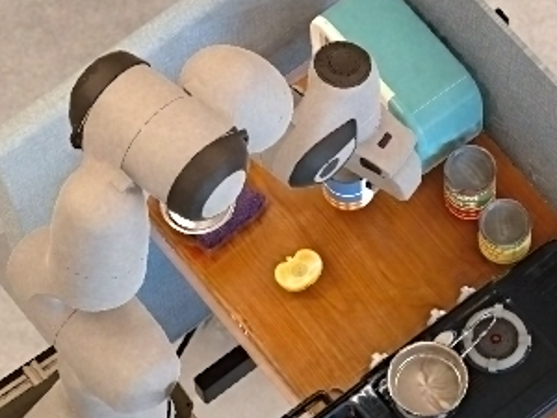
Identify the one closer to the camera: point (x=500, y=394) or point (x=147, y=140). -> Out of point (x=500, y=394) and point (x=147, y=140), closest to the camera is point (x=147, y=140).
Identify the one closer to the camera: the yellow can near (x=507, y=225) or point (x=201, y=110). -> Out of the yellow can near (x=507, y=225) and point (x=201, y=110), closest to the camera is point (x=201, y=110).
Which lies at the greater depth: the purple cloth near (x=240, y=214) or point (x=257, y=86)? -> When the purple cloth near (x=240, y=214) and point (x=257, y=86) are compared by camera distance, the farther is the purple cloth near (x=240, y=214).
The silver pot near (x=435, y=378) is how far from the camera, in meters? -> The estimated depth of the silver pot near (x=435, y=378) from the camera is 4.21 metres.
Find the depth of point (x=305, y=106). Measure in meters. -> The depth at point (x=305, y=106) is 4.03 metres.
